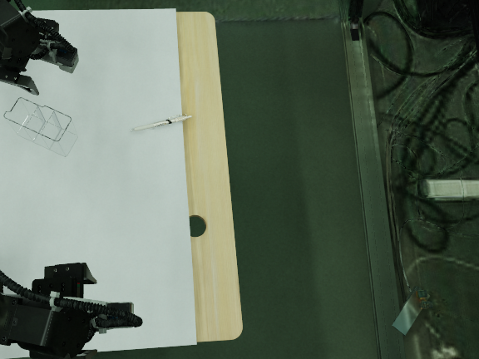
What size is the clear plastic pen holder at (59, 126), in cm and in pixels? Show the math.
Real size: about 15.2 cm
Opposite edges: (10, 110), (76, 141)
Size in the image = sqrt((76 - 10)^2 + (141 - 110)^2) = 73 px
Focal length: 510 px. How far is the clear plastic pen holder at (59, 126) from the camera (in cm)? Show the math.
Depth = focal length * real size / size in the image = 510 * 15.2 / 73 = 106.2 cm
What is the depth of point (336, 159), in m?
1.887
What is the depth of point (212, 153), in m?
1.187
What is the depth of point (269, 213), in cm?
180.7
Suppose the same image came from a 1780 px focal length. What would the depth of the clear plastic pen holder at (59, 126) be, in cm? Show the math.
Depth = focal length * real size / size in the image = 1780 * 15.2 / 73 = 370.6 cm
